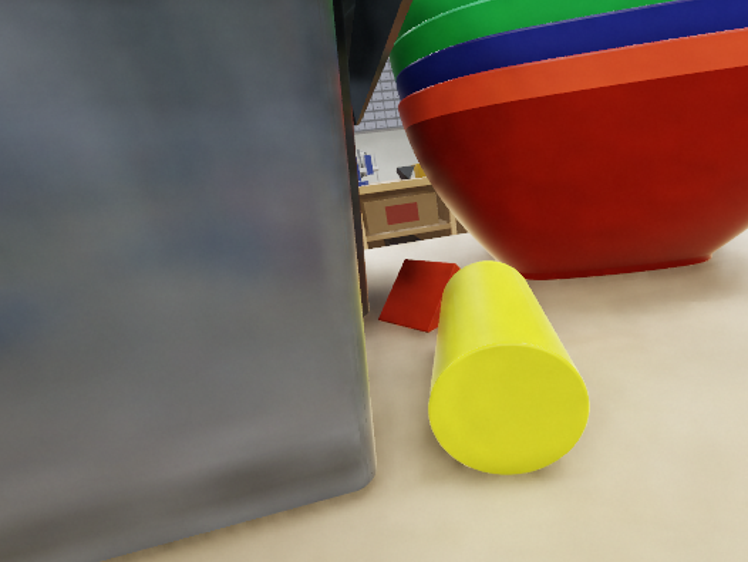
Input: How broad is the yellow cylinder? Use centimeters. Answer in JSON.
Output: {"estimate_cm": 2.8}
Input: So how far away from us is the yellow cylinder in this picture? Use centimeters. Answer in JSON.
Output: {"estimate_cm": 6.6}
